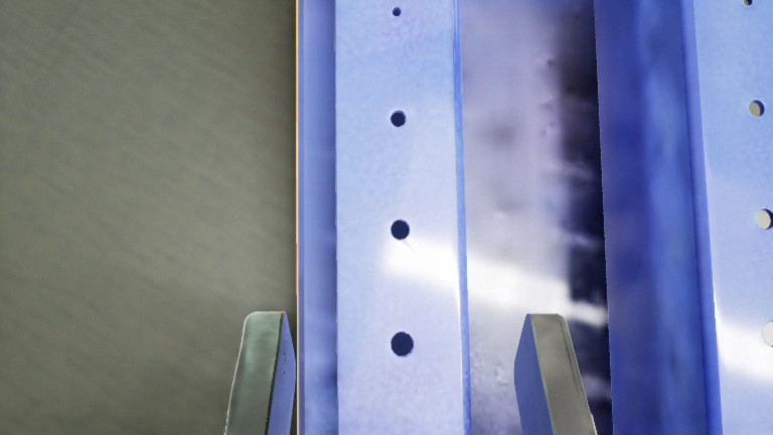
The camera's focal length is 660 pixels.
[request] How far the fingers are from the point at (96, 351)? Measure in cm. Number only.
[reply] 11.8
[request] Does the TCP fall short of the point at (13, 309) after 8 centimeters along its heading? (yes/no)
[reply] No.
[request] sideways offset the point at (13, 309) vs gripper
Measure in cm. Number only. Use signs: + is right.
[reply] -11.8
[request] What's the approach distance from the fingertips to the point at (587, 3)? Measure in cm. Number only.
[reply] 12.2
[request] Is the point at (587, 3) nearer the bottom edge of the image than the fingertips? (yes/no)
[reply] No.
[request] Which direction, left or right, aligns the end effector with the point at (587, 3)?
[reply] right
